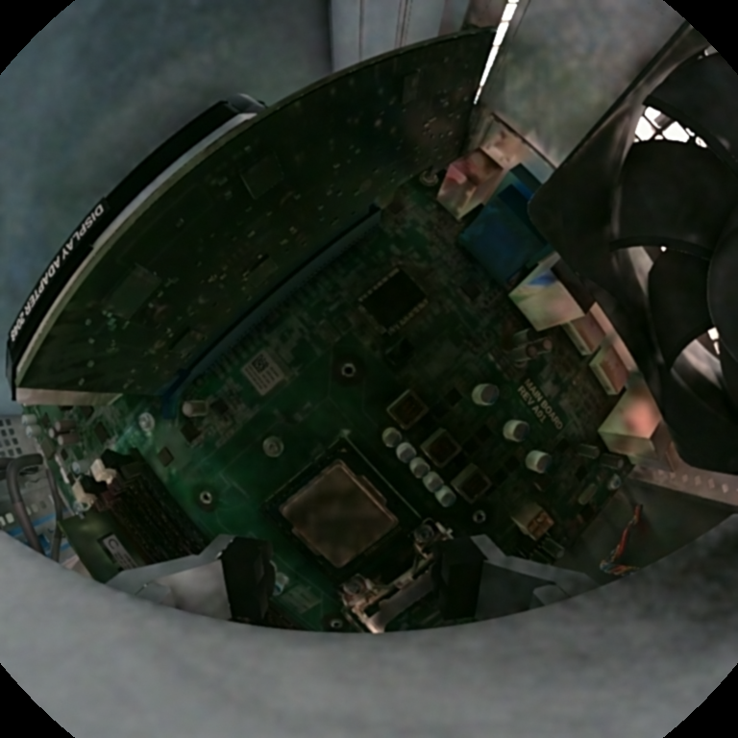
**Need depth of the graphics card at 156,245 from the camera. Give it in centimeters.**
roughly 5.0 centimeters

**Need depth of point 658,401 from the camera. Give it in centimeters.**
roughly 6.5 centimeters

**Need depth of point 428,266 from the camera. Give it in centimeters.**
roughly 11.8 centimeters

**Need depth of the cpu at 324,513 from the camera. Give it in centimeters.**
roughly 10.3 centimeters

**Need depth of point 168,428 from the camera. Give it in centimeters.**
roughly 11.0 centimeters

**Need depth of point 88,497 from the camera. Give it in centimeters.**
roughly 9.2 centimeters

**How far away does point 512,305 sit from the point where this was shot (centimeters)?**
roughly 11.8 centimeters

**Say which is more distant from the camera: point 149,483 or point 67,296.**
point 149,483

